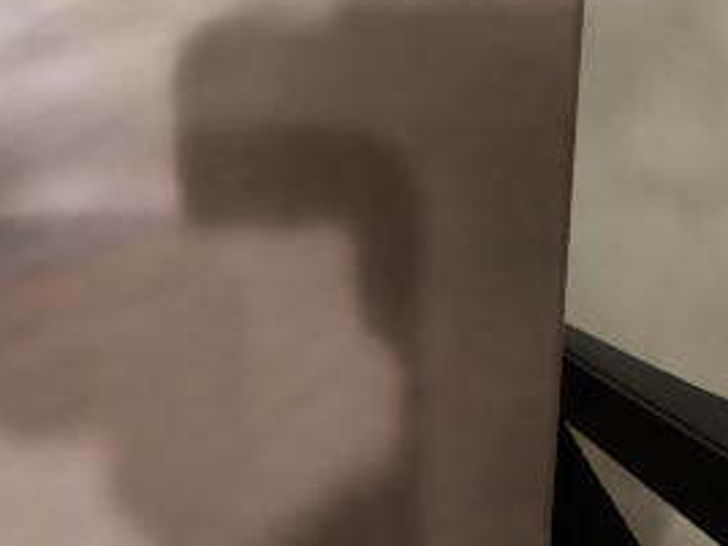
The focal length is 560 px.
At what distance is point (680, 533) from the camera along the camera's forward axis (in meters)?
0.17

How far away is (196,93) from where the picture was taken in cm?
4.0

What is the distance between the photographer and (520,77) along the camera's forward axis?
49mm

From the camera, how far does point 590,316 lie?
14.1 cm

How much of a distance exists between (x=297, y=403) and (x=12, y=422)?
0.078 ft

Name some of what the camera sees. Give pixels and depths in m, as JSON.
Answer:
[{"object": "rectangular block", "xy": [153, 373], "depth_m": 0.046}]

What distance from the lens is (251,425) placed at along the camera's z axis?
0.05 meters

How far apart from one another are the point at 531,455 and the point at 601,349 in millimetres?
33

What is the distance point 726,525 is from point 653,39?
0.09 m

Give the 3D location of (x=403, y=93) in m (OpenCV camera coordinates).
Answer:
(0.003, -0.015, 0.046)

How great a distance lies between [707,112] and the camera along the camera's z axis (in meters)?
0.13

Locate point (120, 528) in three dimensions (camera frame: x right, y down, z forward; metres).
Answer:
(-0.021, 0.021, 0.050)

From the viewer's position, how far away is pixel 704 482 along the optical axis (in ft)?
0.23

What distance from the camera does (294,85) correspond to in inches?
1.69
